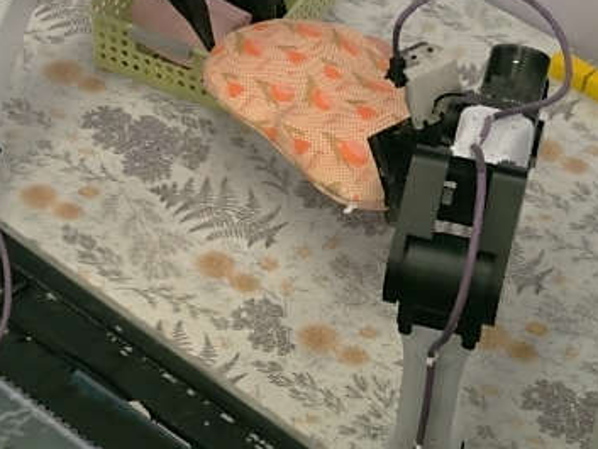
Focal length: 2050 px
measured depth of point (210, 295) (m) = 2.13
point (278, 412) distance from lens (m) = 2.01
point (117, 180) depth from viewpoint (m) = 2.25
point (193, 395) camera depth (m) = 2.02
